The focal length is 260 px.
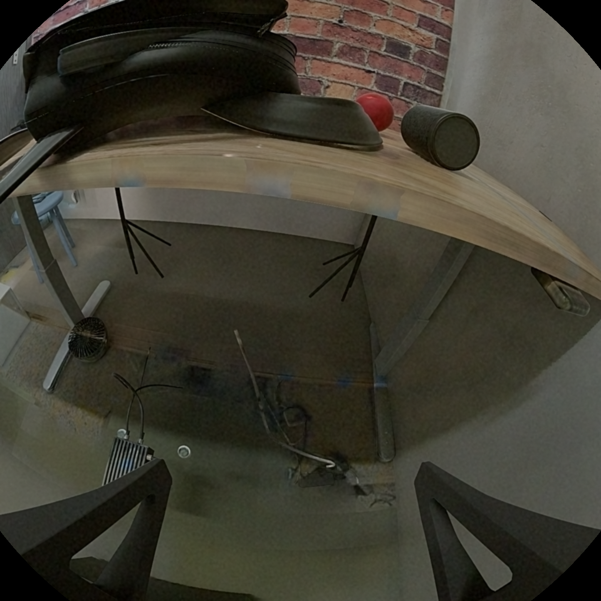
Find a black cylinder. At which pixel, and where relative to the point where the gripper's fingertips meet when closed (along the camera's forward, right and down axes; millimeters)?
(461,135), offset (153, 201, -270)

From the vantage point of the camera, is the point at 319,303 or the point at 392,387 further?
the point at 319,303

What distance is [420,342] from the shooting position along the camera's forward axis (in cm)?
81.2

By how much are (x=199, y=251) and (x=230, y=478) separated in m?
1.23

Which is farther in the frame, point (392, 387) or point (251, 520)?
point (392, 387)

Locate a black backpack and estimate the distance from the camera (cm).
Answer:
(156,67), 10.7 cm

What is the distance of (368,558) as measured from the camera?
20.63 inches

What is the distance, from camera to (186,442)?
735 millimetres

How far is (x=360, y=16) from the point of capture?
43.4cm

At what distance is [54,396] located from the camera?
2.219ft

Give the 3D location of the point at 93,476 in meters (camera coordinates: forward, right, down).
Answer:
(0.540, -0.702, 0.598)

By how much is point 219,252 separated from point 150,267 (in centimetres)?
42.4

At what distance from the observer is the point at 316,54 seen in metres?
0.54

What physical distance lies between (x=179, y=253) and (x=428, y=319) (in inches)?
53.36

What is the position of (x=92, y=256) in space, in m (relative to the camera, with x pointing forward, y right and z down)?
(1.287, -1.332, -0.281)

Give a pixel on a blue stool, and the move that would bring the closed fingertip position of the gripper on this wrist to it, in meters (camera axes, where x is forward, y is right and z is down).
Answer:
(52, 196), offset (0.852, -1.423, -0.664)

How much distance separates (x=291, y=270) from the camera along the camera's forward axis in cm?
147.3

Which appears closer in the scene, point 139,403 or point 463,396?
point 139,403

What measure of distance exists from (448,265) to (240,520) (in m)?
0.98

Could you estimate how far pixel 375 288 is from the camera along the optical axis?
130.0 cm
